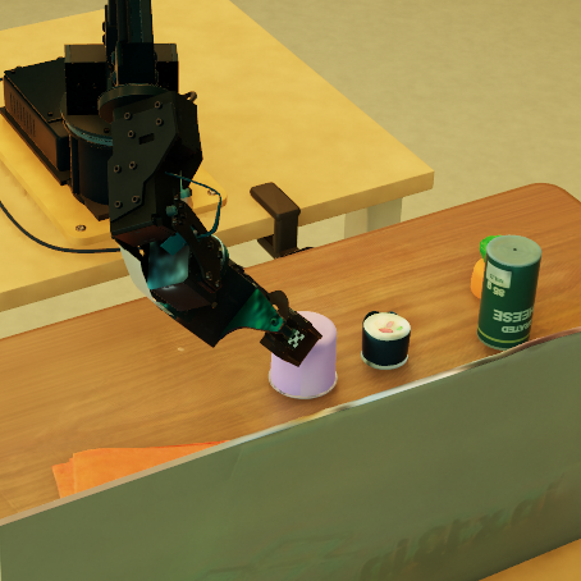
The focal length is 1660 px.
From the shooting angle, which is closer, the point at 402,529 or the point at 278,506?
the point at 278,506

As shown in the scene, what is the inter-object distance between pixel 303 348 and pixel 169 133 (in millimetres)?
194

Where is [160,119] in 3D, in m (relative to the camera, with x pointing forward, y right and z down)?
(1.011, -0.079, -0.103)

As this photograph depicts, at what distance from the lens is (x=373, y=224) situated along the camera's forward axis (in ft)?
4.88

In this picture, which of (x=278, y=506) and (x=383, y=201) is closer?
(x=278, y=506)

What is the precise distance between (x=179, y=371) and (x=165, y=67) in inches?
10.54

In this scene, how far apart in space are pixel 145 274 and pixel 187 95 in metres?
0.38

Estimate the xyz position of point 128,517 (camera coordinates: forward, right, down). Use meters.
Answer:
(0.868, -0.085, 0.119)

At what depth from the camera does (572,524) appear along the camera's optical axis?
1.11 meters

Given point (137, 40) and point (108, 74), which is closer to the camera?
point (137, 40)

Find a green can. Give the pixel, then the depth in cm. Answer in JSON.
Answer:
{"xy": [504, 255], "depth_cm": 118.8}

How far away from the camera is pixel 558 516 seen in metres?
1.10

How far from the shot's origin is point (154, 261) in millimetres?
1042

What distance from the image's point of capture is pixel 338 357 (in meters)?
1.21

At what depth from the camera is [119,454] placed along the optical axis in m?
1.10

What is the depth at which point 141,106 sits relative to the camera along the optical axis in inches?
40.46

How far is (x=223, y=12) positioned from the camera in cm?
169.4

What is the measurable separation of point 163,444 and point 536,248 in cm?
30.6
